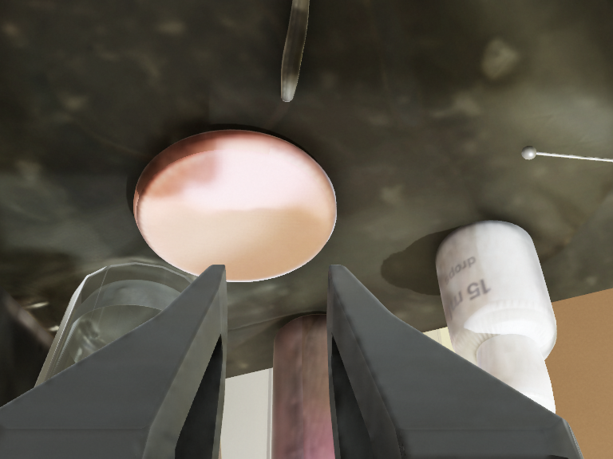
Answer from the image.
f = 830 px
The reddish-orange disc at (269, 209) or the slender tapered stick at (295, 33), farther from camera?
the reddish-orange disc
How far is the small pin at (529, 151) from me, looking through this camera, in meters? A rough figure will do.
0.23 m
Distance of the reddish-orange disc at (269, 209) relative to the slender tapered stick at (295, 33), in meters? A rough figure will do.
0.05 m
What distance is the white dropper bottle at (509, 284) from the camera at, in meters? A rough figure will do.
0.24 m
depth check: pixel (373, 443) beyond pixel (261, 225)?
nope
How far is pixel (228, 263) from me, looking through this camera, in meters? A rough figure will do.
0.25 m
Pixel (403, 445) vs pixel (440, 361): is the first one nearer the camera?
yep
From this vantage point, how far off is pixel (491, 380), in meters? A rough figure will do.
0.10 m
